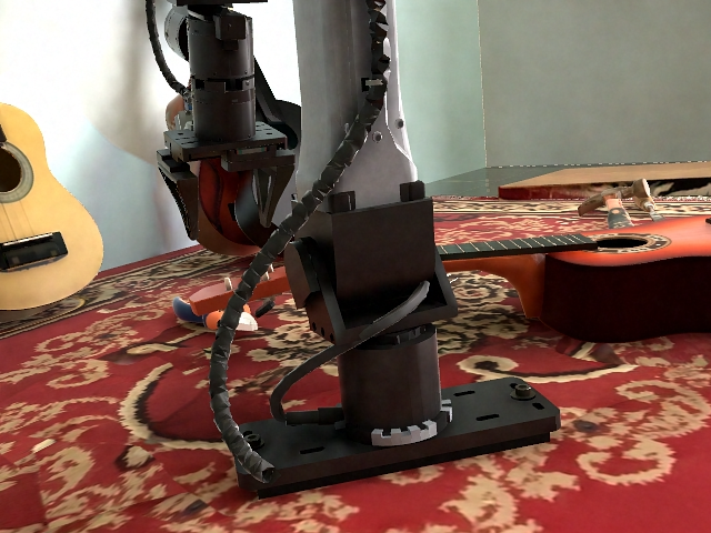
Depth to the small orange red guitar near (x=618, y=267), please. Tell me briefly.
The small orange red guitar near (x=618, y=267) sits about 57.1 cm away.

In this image, is the spot at (x=436, y=308) over 20 cm away from the camera? Yes or no?
yes

depth from camera for the spot at (x=393, y=416)
Tell me briefly.
About 41.5 cm from the camera.

What's the camera depth reading for the spot at (x=326, y=452)? Tell me briefly.
Looks like 41.6 cm.

Estimate the true distance between the spot at (x=393, y=285) and the small orange red guitar near (x=618, y=267). Tell me briefly.
Approximately 23.7 cm.

